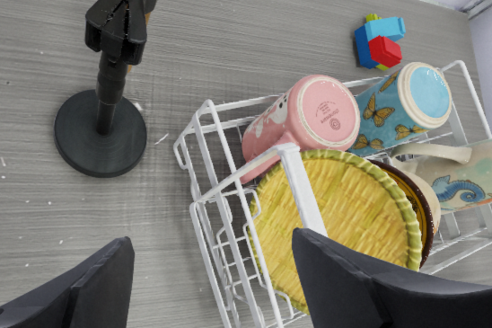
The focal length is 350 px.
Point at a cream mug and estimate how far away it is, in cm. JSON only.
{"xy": [461, 179], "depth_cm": 43.9}
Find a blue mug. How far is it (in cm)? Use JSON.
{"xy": [410, 108], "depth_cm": 40.4}
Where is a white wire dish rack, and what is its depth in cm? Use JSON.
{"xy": [281, 323], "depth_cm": 32.3}
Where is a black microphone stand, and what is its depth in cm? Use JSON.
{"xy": [101, 121], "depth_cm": 38.1}
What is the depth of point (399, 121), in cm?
42.1
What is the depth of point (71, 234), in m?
0.41
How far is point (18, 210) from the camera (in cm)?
39.2
